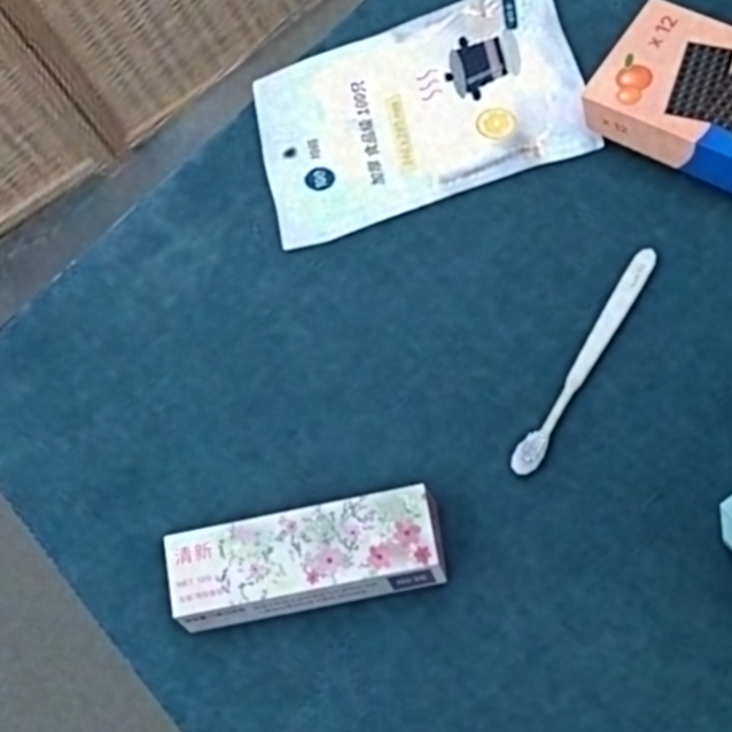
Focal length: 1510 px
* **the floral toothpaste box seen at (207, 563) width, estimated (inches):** 2.8
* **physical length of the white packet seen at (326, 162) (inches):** 10.2
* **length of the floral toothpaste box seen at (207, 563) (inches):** 7.9
